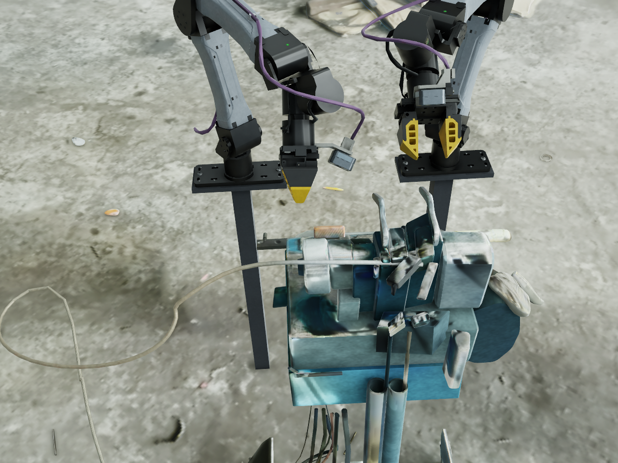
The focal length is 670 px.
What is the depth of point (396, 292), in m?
0.950
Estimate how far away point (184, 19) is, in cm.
126.7
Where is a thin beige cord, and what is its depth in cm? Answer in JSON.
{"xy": [74, 339], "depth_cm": 118.7}
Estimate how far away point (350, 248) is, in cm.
94.5
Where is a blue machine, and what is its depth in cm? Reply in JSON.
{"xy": [393, 334], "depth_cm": 93.0}
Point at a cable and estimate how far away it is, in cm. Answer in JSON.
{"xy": [347, 458], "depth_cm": 120.5}
